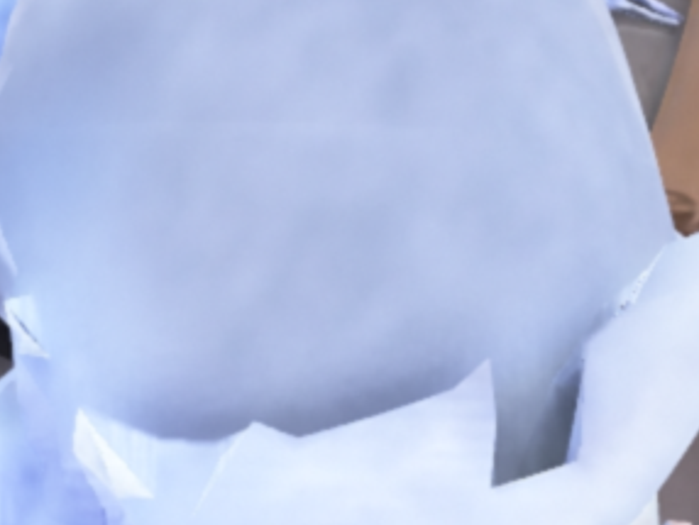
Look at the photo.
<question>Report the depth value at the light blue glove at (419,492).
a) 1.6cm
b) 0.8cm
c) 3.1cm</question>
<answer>c) 3.1cm</answer>
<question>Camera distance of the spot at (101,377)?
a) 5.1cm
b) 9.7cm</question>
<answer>a) 5.1cm</answer>
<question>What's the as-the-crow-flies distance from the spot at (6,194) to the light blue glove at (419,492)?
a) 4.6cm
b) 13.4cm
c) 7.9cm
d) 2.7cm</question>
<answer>a) 4.6cm</answer>
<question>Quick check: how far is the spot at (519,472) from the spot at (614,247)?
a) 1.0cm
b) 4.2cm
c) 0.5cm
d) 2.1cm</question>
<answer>d) 2.1cm</answer>
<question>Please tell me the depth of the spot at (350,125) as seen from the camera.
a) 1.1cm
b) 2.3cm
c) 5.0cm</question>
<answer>c) 5.0cm</answer>
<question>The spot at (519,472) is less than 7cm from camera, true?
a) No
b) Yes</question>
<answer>b) Yes</answer>
